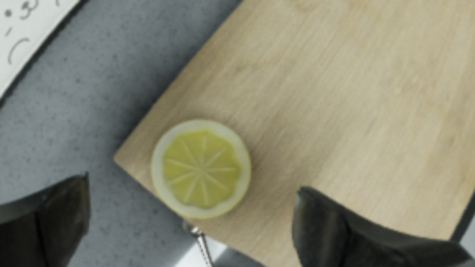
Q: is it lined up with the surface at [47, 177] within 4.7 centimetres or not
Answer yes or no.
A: no
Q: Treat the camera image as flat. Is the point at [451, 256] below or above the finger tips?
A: below
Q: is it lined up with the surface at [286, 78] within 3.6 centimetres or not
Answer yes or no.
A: no
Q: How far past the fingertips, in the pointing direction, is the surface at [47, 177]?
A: 0.070 metres
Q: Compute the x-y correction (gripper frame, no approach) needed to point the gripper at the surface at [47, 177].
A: left by 0.105 metres, down by 0.030 metres
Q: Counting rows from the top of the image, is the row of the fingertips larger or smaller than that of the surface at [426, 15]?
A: larger
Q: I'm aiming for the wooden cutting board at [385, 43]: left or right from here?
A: right
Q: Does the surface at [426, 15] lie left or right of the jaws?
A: right
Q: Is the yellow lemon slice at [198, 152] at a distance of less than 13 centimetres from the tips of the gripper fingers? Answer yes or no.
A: yes
